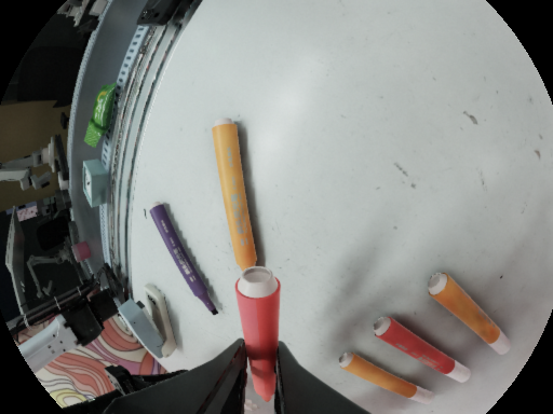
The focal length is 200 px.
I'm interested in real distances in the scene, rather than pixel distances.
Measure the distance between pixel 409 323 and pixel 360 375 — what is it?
6.1 centimetres

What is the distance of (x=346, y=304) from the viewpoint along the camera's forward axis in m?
0.124

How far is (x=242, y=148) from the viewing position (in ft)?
0.423

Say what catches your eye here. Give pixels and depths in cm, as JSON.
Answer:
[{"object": "stapler", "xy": [133, 314], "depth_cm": 18.6}, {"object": "purple pen", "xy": [159, 221], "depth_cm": 16.5}, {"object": "pinkish-red pen", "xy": [262, 345], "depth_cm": 6.9}, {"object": "green snack bag", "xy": [99, 110], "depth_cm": 17.9}, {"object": "orange pen", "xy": [227, 132], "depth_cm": 11.5}]

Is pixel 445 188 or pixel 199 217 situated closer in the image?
pixel 445 188

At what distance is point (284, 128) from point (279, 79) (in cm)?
3.3

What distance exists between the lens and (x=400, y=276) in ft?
0.343

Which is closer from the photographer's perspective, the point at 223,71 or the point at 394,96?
the point at 394,96

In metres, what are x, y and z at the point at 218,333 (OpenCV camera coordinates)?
(-0.067, 0.147, 0.198)

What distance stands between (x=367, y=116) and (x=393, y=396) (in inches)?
10.47

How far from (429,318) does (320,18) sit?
213mm

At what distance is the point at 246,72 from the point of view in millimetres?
115

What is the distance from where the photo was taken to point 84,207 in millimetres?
369

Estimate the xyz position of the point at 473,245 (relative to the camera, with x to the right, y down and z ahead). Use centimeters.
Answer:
(11.9, 2.3, 8.0)

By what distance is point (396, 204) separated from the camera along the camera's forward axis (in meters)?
0.098

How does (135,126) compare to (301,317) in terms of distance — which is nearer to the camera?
(301,317)

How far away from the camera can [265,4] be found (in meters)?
0.095

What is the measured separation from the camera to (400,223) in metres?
0.099
